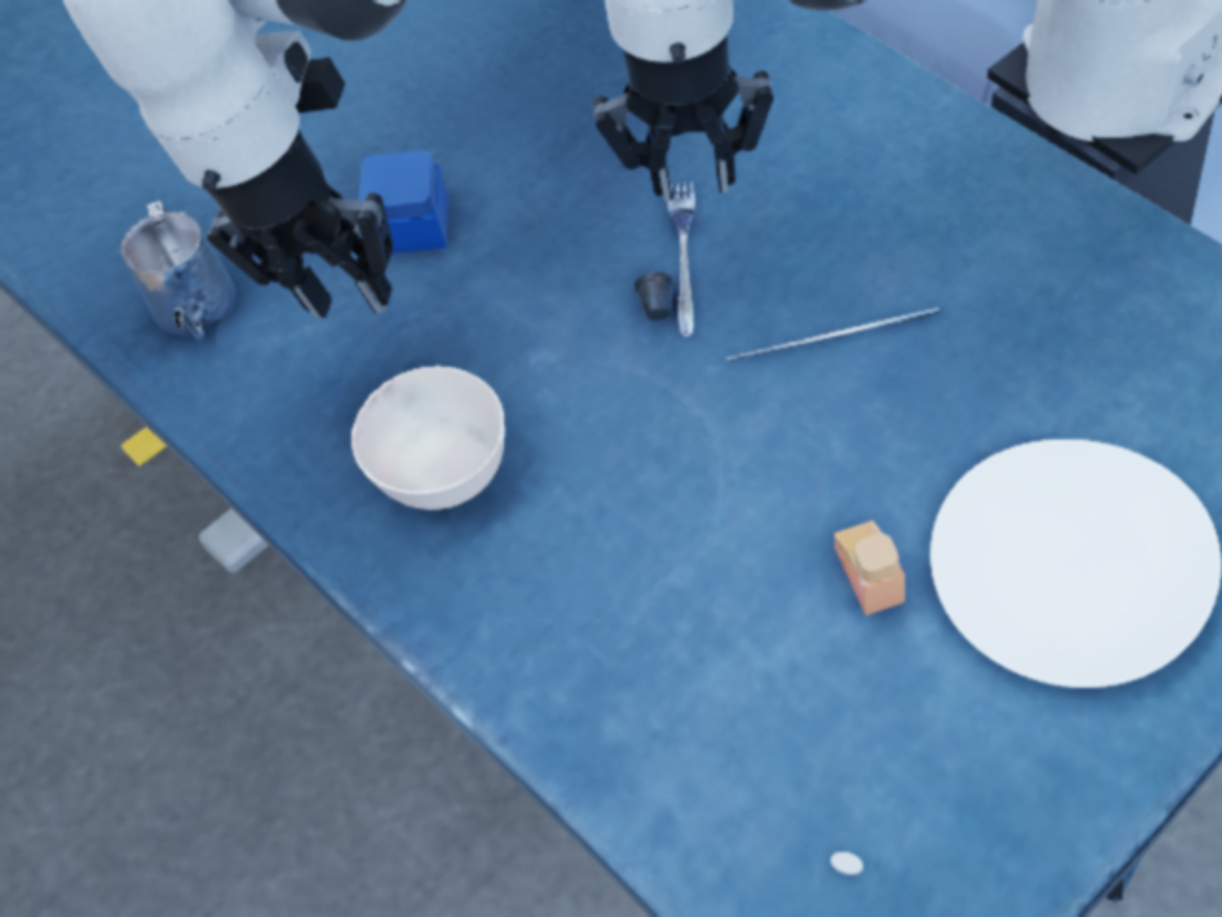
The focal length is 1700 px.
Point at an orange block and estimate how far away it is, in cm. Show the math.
Pixel: (867, 549)
Edge pixels: (856, 525), (889, 607)
Span in the image = √((889 - 856)² + (607 - 525)²) = 88 px
True span ≈ 6.5 cm
Distance from the camera = focal length × true span / span in the image = 1700 × 6.5 / 88 = 125.6 cm
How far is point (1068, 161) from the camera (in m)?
1.453
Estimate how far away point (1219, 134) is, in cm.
204.2
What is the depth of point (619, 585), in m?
1.258
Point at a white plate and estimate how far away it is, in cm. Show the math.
Pixel: (1098, 608)
Edge pixels: (933, 527), (1216, 598)
Span in the image = √((1216 - 933)² + (598 - 527)²) = 292 px
True span ≈ 20.5 cm
Distance from the camera = focal length × true span / span in the image = 1700 × 20.5 / 292 = 119.3 cm
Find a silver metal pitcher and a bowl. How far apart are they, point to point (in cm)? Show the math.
Silver metal pitcher: pixel (193, 293), depth ≈ 139.0 cm
Bowl: pixel (459, 447), depth ≈ 133.3 cm
Difference across the image ≈ 26.0 cm
Depth difference = 139.0 - 133.3 = 5.7 cm
Distance = √(difference across the image² + depth difference²) = √(26.0² + 5.7²) = 26.6 cm
